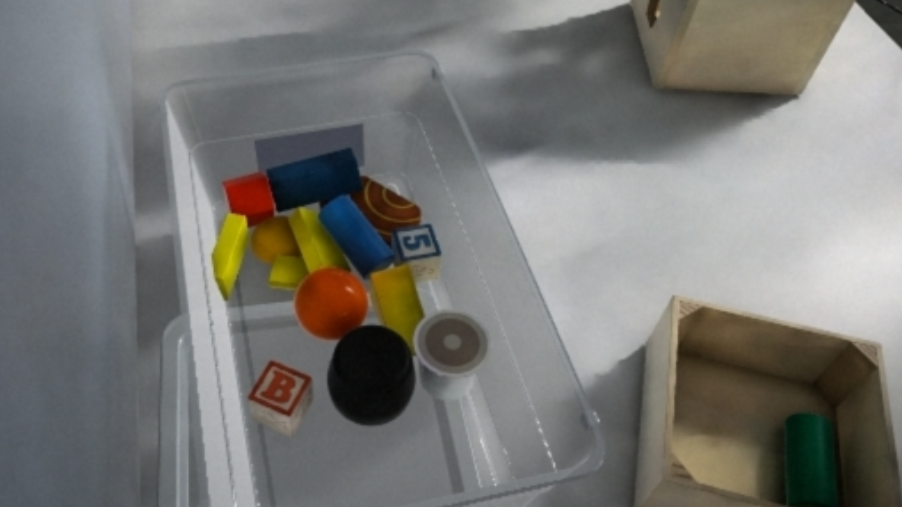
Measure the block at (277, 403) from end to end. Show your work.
Physical size ≈ 4.0 cm
Endpoints: (266, 426), (294, 370)
Size in the image = √((294 - 266)² + (426 - 370)²) = 63 px
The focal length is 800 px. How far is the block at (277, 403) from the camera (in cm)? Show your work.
Depth = focal length · physical size / size in the image = 800 · 4.0 / 63 = 50.8 cm
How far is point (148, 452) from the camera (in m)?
0.517
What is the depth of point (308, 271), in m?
0.576
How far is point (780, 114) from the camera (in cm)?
74.3
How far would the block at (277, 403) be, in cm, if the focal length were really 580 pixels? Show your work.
Depth = focal length · physical size / size in the image = 580 · 4.0 / 63 = 36.8 cm
